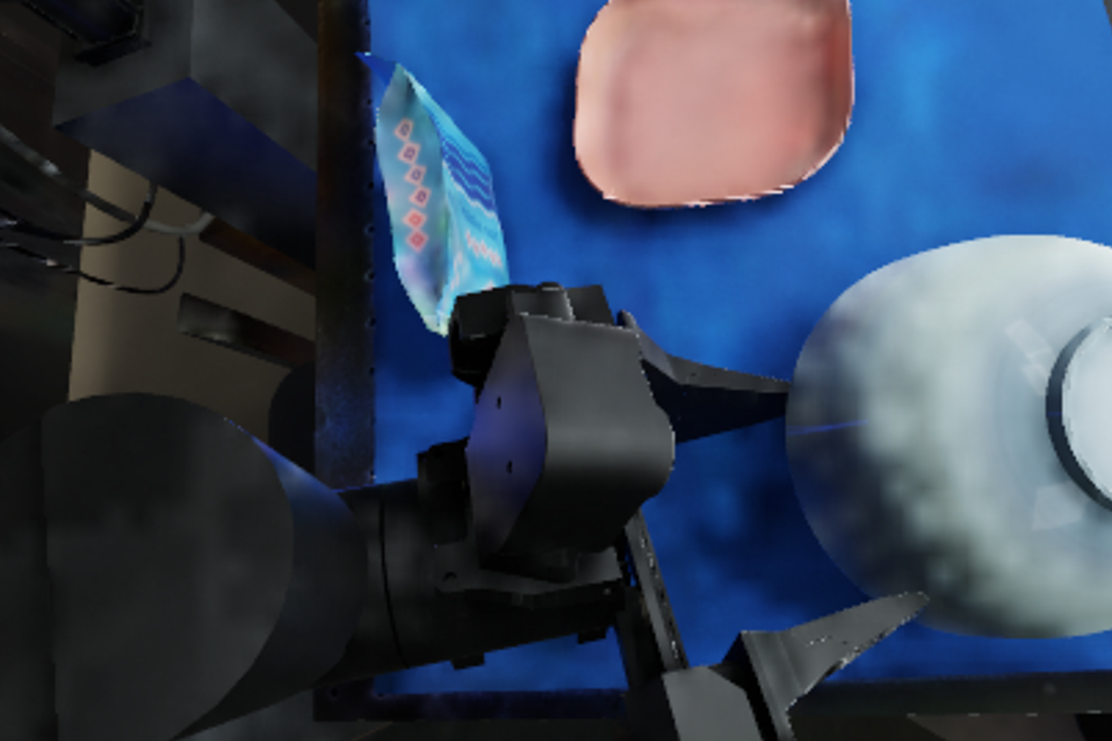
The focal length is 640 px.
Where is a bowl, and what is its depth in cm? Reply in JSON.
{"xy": [994, 369], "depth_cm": 18.0}
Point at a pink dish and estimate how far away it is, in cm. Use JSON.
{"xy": [670, 64], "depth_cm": 34.3}
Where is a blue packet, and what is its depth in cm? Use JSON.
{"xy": [424, 164], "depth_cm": 29.3}
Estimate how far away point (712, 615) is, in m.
0.287
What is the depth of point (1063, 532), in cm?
17.5
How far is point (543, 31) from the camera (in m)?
0.372
